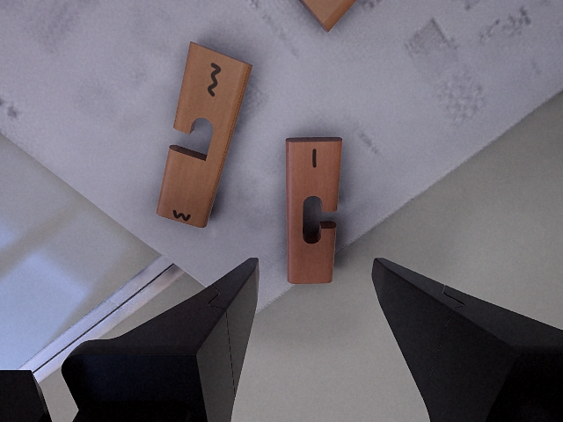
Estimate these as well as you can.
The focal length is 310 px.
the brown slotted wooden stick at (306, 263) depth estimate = 18.8 centimeters
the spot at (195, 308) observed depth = 8.4 centimeters
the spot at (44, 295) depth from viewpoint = 21.3 centimeters
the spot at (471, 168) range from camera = 17.4 centimeters
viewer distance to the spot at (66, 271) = 20.4 centimeters
